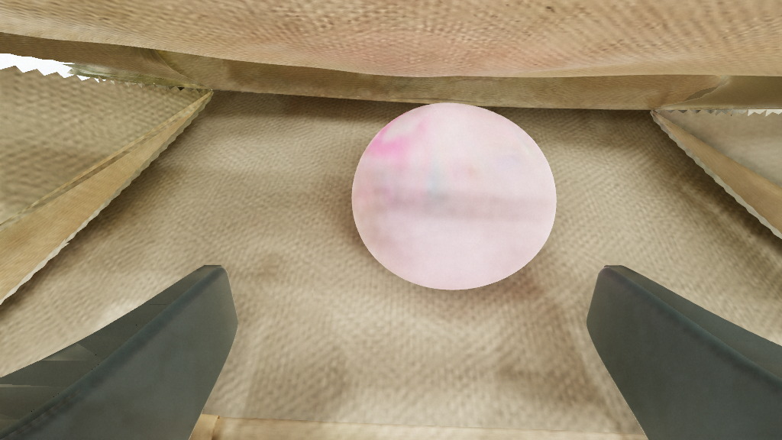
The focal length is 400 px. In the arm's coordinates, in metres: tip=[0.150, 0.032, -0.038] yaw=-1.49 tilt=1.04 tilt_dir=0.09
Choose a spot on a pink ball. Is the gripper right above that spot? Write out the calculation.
Pink ball: at (468, 184)
Spot straight below the gripper: (409, 320)
Error right in the image: about 0.015 m
Error up in the image: about 0.023 m
Image right, in the arm's axes = (cos(yaw), sin(yaw)) = (cos(-1.49), sin(-1.49)) = (0.081, -0.997)
Image up, in the arm's axes = (-sin(yaw), cos(yaw)) = (0.997, 0.081)
Move = error right * image right + error up * image up = 0.015 * (0.081, -0.997) + 0.023 * (0.997, 0.081) = (0.024, -0.013) m
New position = tip + move = (0.150, 0.032) + (0.024, -0.013) = (0.174, 0.019) m
Length of the move = sqrt(0.024^2 + (-0.013)^2) = 0.027 m
Lined up (within 0.02 m)? 0.027 >= 0.02, so no
